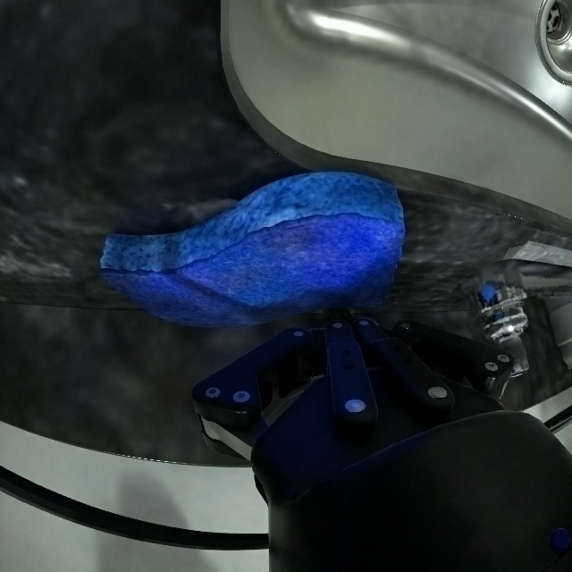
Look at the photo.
Q: what's the real distance the blue cleaning cloth @ (253,275) to the spot at (317,411)
A: Roughly 48 millimeters
Q: how far is it the spot at (433,387) to the spot at (392,87)
A: Roughly 159 millimeters
Q: What's the distance between the spot at (14,226) and the spot at (565,423)?
A: Roughly 257 millimeters
Q: Find the distance between the spot at (355,228) and the spot at (316,195).
A: Roughly 14 millimeters
